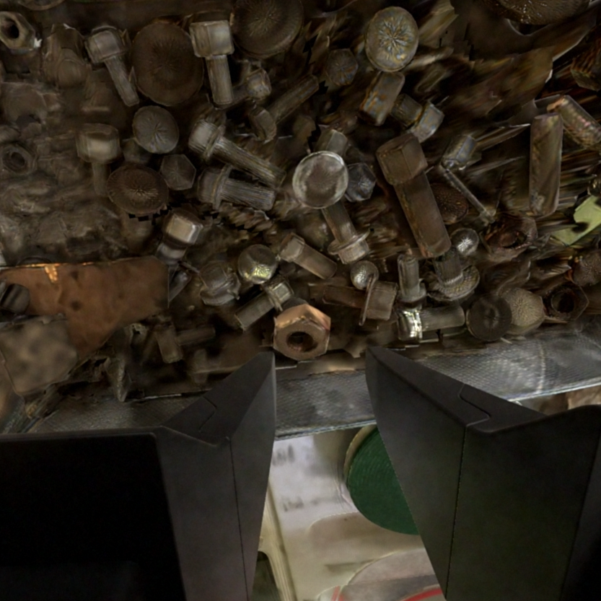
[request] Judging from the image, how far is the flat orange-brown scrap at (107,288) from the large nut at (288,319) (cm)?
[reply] 6.4
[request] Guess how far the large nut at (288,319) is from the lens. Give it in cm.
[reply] 13.2
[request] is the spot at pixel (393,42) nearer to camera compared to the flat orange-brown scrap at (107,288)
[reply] yes
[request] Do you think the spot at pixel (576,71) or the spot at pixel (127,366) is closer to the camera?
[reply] spot at pixel (576,71)
